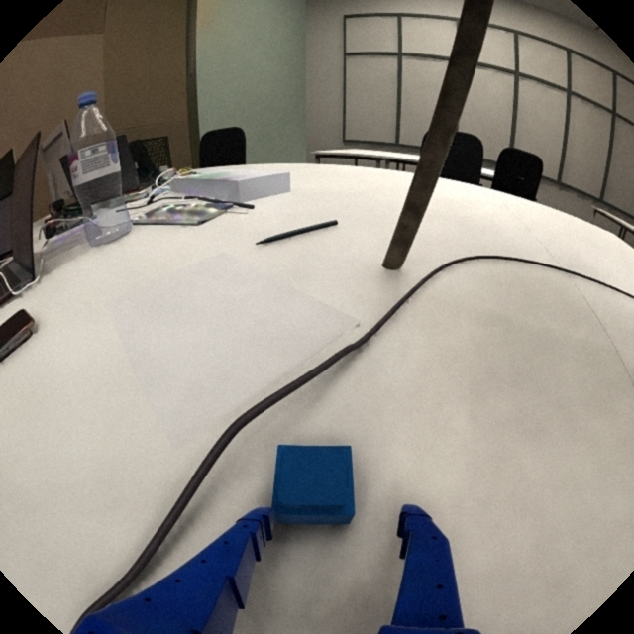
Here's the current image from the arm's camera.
1. Of the spot at column 363, row 399 and the black cable seen at column 144, row 559, which has the smaller depth?
The black cable seen at column 144, row 559
2. Between the blue block seen at column 299, row 489 and the phone seen at column 10, row 332, what's closest to the camera?
The blue block
3. Quick check: how far is the spot at column 456, row 58 from the water bottle seen at column 103, row 212? Round it.
Roughly 55 cm
4. Seen from the camera, which is farther off, the pen seen at column 285, row 235 or the spot at column 232, row 417?
The pen seen at column 285, row 235
5. The water bottle seen at column 103, row 212 closer than 80 cm to the lens? Answer yes or no.
Yes
6. Camera-to-spot at column 188, row 459 range? Round it.
Roughly 12 cm
7. Which is nearer to the camera, would you say: the spot at column 328, row 266 or the spot at column 555, row 520?
The spot at column 555, row 520
